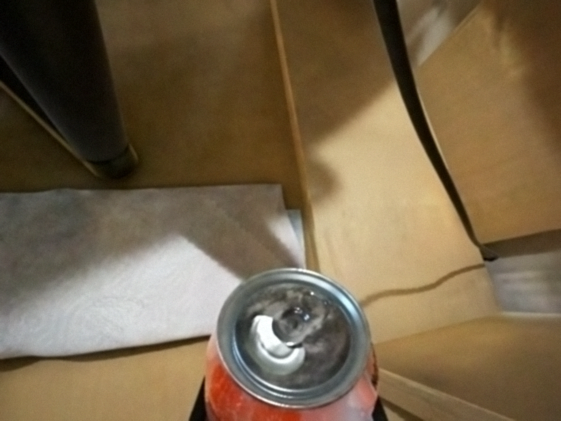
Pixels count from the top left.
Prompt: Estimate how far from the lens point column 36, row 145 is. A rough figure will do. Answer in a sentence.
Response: Relative to the camera, point column 36, row 145 sits at a depth of 0.22 m.

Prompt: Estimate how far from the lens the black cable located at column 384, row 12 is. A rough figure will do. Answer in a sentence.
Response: Relative to the camera, the black cable located at column 384, row 12 sits at a depth of 0.06 m.

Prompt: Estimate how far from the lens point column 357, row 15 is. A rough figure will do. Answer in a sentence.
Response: Relative to the camera, point column 357, row 15 sits at a depth of 0.44 m.

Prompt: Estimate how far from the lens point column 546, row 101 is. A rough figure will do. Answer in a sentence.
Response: Relative to the camera, point column 546, row 101 sits at a depth of 0.27 m.

